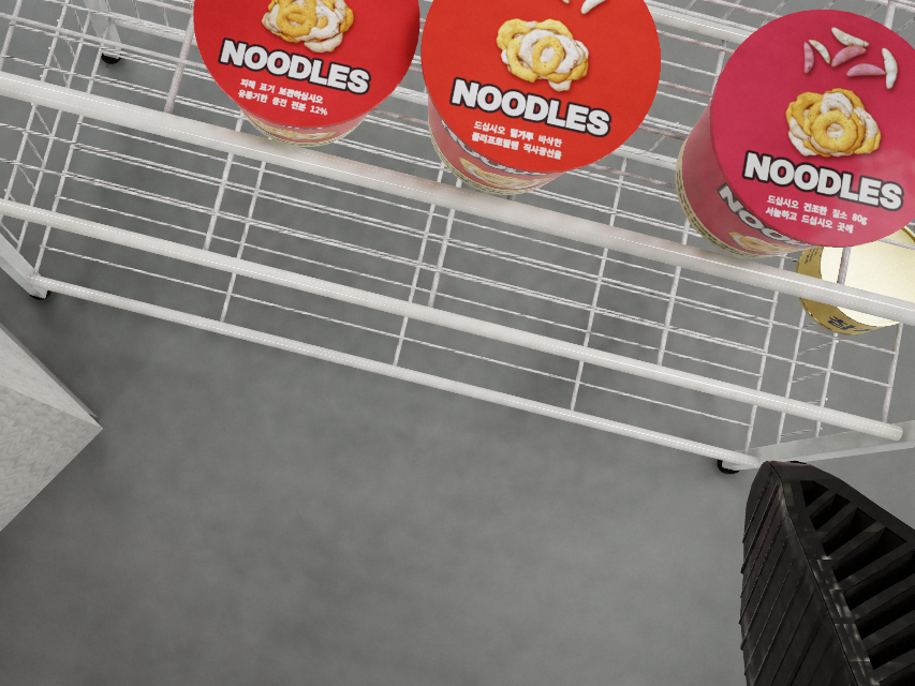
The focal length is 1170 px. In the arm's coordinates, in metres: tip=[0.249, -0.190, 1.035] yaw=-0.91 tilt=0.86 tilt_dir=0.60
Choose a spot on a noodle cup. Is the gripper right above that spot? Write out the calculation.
Noodle cup: at (782, 179)
Where the gripper would land: (283, 485)
Offset right in the picture ≈ 0.187 m
Offset up in the picture ≈ 0.109 m
Picture right, in the arm's axes = (cos(yaw), sin(yaw)) = (cos(-0.91), sin(-0.91)) = (0.614, -0.790)
Picture up, in the arm's axes = (-sin(yaw), cos(yaw)) = (0.790, 0.614)
Move = offset right × picture right + offset up × picture up = 0.187 × (0.614, -0.790) + 0.109 × (0.790, 0.614) = (0.201, -0.081) m
New position = tip + move = (0.249, -0.190) + (0.201, -0.081) = (0.450, -0.271) m
Distance to move = √(0.201² + (-0.081)²) = 0.217 m
Lined up (within 0.02 m)? 0.217 ≥ 0.02, so no
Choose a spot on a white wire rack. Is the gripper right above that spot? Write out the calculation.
White wire rack: at (260, 148)
Where the gripper would land: (283, 485)
Offset right in the picture ≈ -0.015 m
Offset up in the picture ≈ 0.138 m
Picture right, in the arm's axes = (cos(yaw), sin(yaw)) = (cos(-0.91), sin(-0.91)) = (0.614, -0.790)
Picture up, in the arm's axes = (-sin(yaw), cos(yaw)) = (0.790, 0.614)
Move = offset right × picture right + offset up × picture up = -0.015 × (0.614, -0.790) + 0.138 × (0.790, 0.614) = (0.100, 0.097) m
New position = tip + move = (0.249, -0.190) + (0.100, 0.097) = (0.349, -0.093) m
Distance to move = √(0.100² + 0.097²) = 0.139 m
Lined up (within 0.02 m)? 0.139 ≥ 0.02, so no
